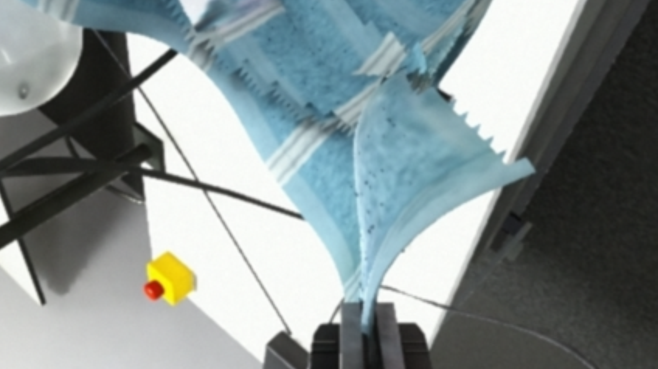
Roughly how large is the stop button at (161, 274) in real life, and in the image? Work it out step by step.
Real size ~ 10.8 cm
Opposite edges: (149, 262), (184, 297)
Size in pixels = sqrt((184 - 149)**2 + (297 - 262)**2) = 49 px
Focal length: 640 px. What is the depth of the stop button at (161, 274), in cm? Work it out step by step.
Depth = focal length * real size / size in pixels = 640 * 10.8 / 49 = 141.1 cm
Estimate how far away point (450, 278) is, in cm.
81.5
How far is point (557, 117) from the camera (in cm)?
113.2
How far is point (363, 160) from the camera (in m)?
0.138
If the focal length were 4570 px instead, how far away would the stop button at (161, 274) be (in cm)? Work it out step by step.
Depth = focal length * real size / size in pixels = 4570 * 10.8 / 49 = 1007.3 cm
